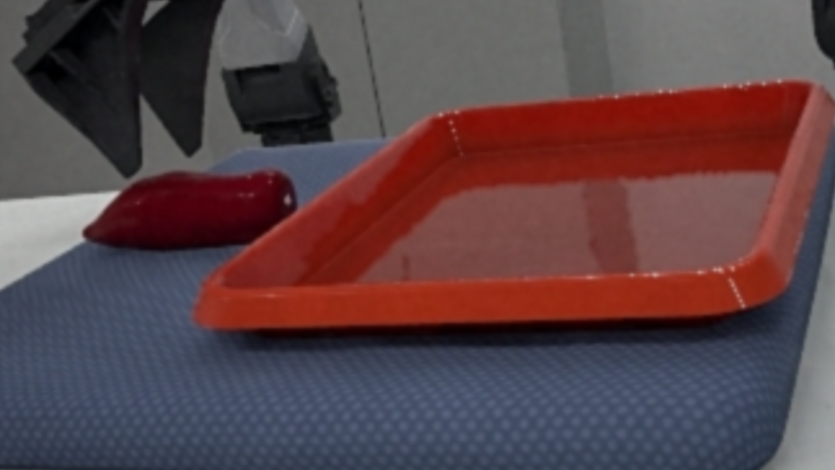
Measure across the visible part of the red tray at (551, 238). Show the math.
True size ≈ 26.4 cm
Opposite edges: (248, 247), (813, 198)
Size in pixels = sqrt((813 - 248)^2 + (247 - 198)^2) = 567 px
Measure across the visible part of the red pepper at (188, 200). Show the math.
True size ≈ 4.5 cm
Opposite edges: (188, 170), (190, 249)
Size in pixels = sqrt((190 - 188)^2 + (249 - 170)^2) = 79 px
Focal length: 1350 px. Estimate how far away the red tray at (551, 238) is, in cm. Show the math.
Depth = focal length * true size / size in pixels = 1350 * 26.4 / 567 = 62.9 cm
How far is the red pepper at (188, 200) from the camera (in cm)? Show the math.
Depth = focal length * true size / size in pixels = 1350 * 4.5 / 79 = 76.9 cm
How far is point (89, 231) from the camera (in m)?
0.780
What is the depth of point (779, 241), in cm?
54.2
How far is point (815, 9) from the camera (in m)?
0.998
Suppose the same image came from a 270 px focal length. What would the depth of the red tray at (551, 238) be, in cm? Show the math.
Depth = focal length * true size / size in pixels = 270 * 26.4 / 567 = 12.6 cm
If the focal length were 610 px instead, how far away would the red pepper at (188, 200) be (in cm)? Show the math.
Depth = focal length * true size / size in pixels = 610 * 4.5 / 79 = 34.7 cm
